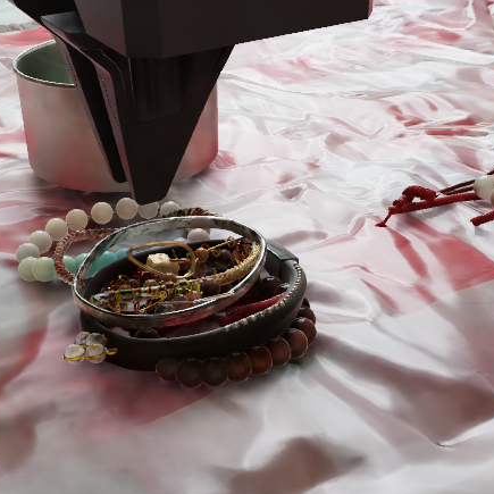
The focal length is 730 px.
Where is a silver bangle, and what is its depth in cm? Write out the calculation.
Pixel: (123, 235)
Endpoints: (71, 284), (265, 259)
Size in the image = √((265 − 71)² + (284 − 259)²) = 196 px
Real size ≈ 6.6 cm
Distance from the camera = focal length × real size ÷ size in the image = 730 × 6.6 ÷ 196 = 24.6 cm
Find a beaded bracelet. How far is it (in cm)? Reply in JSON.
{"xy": [30, 271], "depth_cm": 26.8}
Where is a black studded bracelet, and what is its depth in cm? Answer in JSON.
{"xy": [236, 341], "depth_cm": 21.4}
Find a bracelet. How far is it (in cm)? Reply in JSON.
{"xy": [208, 284], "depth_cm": 23.8}
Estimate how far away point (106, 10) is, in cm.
15.2
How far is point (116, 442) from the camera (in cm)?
19.9
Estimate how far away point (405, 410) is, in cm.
21.0
